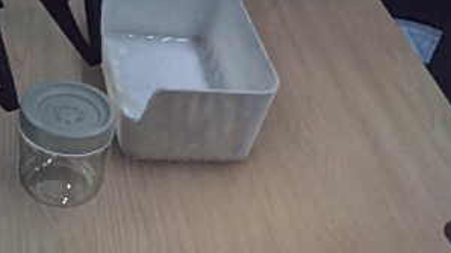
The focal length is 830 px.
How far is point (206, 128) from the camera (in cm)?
77.2
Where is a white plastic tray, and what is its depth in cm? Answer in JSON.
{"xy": [218, 100], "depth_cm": 74.8}
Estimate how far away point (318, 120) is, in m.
0.903
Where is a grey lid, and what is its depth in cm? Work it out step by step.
Pixel: (52, 112)
Endpoints: (18, 117), (116, 117)
Size in the image = 116 - 18 = 98 px
Actual size ≈ 7.9 cm
Depth = focal length × actual size / size in the image = 830 × 7.9 / 98 = 66.9 cm
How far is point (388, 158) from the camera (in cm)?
87.8
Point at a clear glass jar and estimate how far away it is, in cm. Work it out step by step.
Pixel: (70, 171)
Endpoints: (16, 165), (104, 177)
Size in the image = √((104 - 16)² + (177 - 165)²) = 89 px
Actual size ≈ 7.4 cm
Depth = focal length × actual size / size in the image = 830 × 7.4 / 89 = 69.0 cm
